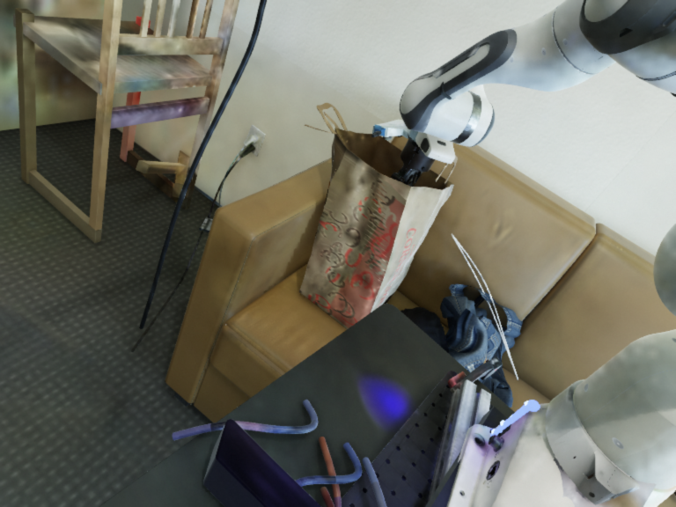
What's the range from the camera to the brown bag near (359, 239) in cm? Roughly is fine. 102cm
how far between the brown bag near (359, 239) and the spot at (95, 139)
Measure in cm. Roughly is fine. 90cm
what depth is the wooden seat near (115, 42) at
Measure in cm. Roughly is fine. 117cm
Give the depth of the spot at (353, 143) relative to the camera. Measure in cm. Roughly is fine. 108cm
